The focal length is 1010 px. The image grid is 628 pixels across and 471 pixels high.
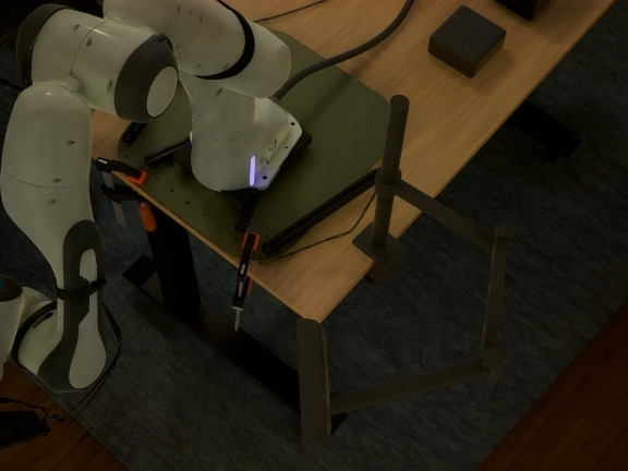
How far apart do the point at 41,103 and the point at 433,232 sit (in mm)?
1653

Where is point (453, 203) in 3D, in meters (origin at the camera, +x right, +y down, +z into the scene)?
(0.384, -0.089, 2.797)

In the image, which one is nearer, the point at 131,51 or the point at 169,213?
the point at 131,51

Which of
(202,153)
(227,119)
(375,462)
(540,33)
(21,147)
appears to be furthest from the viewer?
(375,462)

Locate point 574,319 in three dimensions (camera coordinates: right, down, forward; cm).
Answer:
(67.6, 22.0, 262.6)

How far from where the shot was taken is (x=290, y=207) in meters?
1.889

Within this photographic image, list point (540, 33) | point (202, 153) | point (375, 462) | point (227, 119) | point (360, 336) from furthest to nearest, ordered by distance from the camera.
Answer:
point (360, 336) > point (375, 462) > point (540, 33) > point (202, 153) > point (227, 119)

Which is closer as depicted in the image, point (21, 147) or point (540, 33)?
point (21, 147)

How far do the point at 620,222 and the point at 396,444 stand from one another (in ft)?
2.956

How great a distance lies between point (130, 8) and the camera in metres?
1.324

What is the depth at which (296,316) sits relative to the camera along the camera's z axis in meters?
2.616

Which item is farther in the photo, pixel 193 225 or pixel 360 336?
pixel 360 336

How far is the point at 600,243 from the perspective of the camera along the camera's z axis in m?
2.742

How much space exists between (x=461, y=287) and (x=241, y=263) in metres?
1.007

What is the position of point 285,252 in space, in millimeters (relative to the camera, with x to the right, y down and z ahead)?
(-52, 31, 1844)

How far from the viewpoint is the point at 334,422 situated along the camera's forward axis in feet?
7.903

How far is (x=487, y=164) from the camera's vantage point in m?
2.864

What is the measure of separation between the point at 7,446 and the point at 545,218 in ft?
5.871

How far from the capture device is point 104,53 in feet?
4.150

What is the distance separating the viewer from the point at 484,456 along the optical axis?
8.006ft

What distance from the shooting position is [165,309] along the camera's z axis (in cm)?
255.5

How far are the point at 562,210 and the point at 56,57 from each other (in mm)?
1823

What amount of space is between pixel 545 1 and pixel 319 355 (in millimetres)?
1143
